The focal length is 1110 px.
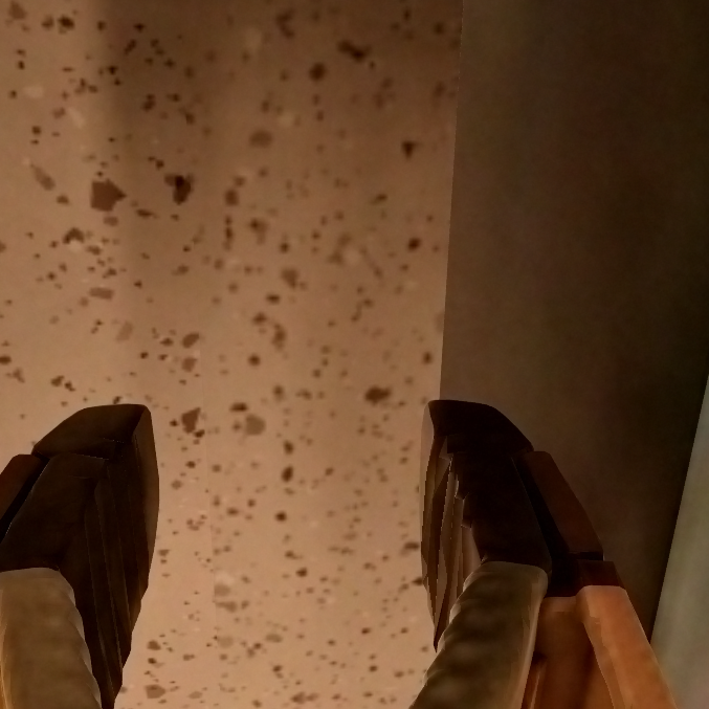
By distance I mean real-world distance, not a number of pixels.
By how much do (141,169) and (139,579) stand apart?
1.552ft

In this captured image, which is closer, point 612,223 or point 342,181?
point 612,223

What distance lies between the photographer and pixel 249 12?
56.8cm

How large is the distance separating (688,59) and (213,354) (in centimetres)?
57.3

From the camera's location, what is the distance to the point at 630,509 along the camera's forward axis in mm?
158

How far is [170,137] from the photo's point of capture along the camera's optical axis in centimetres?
60.1

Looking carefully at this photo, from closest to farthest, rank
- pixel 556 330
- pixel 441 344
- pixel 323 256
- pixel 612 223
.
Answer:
1. pixel 612 223
2. pixel 556 330
3. pixel 323 256
4. pixel 441 344

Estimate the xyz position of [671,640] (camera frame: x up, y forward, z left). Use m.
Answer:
(-0.039, 0.155, -0.043)

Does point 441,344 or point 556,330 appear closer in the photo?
point 556,330

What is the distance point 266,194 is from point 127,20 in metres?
0.123

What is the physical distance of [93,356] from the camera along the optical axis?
0.676m

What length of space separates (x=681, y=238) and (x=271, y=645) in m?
0.753

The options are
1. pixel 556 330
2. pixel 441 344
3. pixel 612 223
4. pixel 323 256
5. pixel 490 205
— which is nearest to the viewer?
pixel 612 223

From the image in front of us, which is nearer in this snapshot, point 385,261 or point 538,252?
point 538,252

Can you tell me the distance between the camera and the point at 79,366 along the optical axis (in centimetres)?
67.8

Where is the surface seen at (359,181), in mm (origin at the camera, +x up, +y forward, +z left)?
(98, 631, -3)

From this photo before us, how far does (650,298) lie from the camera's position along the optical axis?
145 millimetres

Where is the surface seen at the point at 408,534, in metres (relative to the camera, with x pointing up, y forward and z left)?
(-0.128, 0.795, -0.038)

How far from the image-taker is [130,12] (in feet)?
1.837

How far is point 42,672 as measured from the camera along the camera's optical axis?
0.360ft

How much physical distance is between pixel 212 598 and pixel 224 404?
0.575 ft

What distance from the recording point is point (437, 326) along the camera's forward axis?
0.695 metres

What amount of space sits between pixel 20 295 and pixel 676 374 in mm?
560
